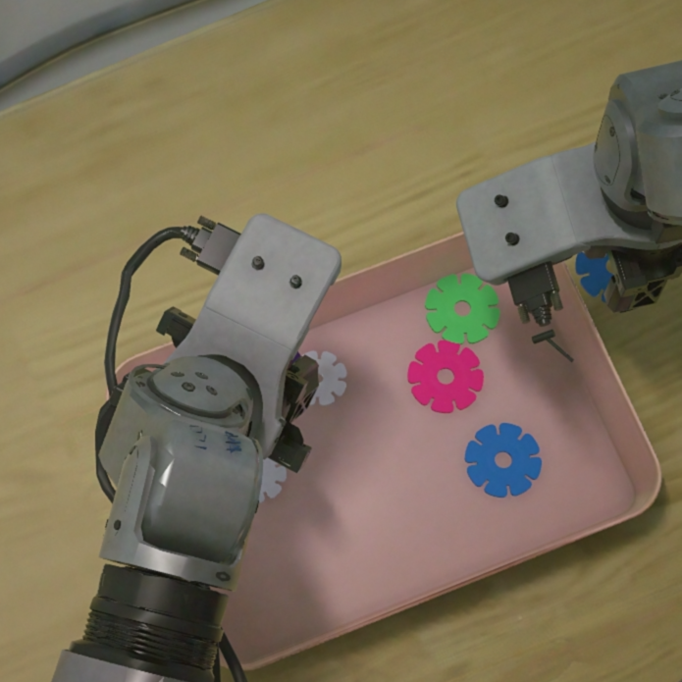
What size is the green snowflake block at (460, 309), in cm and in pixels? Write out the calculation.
Real span ≈ 4.0 cm
Endpoints: (426, 309), (498, 309)
Span in the image = 498 - 426 = 72 px
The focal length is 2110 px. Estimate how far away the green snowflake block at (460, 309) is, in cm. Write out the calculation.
Distance = focal length · real span / span in the image = 2110 · 4.0 / 72 = 117.2 cm
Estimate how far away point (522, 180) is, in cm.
102.0
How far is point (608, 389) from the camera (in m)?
1.139
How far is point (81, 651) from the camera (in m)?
0.871
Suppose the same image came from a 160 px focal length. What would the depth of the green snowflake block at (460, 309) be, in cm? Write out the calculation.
Distance = focal length · real span / span in the image = 160 · 4.0 / 72 = 8.9 cm
